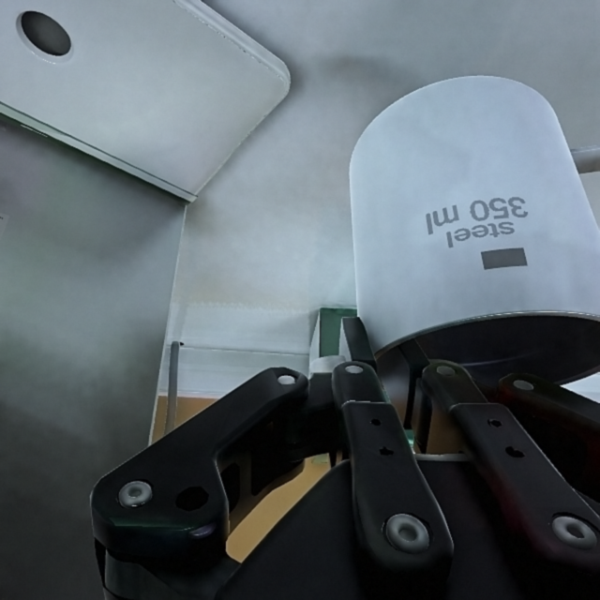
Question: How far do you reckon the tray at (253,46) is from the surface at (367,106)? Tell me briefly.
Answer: It's about 2.8 in.

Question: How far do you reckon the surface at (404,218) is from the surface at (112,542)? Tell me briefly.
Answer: It's about 4.6 in.

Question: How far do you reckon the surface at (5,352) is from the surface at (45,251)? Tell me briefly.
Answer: It's about 1.9 in.

